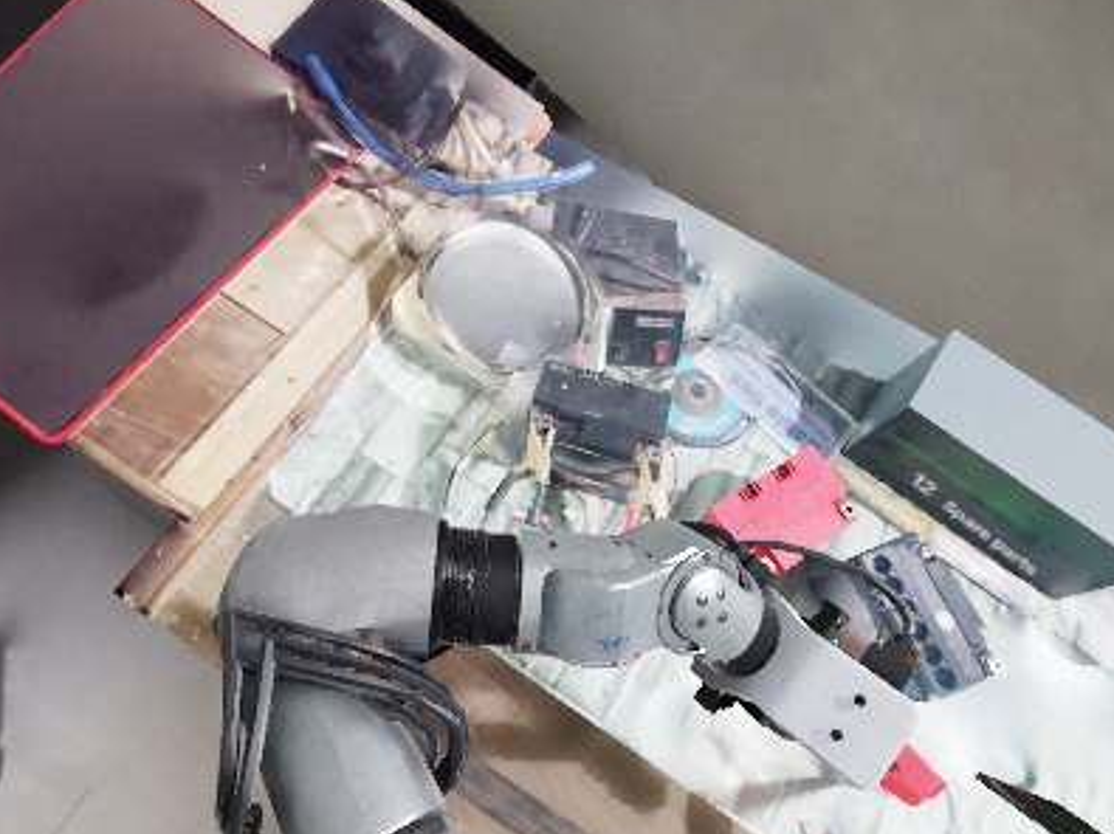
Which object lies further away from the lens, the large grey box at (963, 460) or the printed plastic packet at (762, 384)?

The printed plastic packet

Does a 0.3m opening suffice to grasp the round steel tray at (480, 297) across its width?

Yes

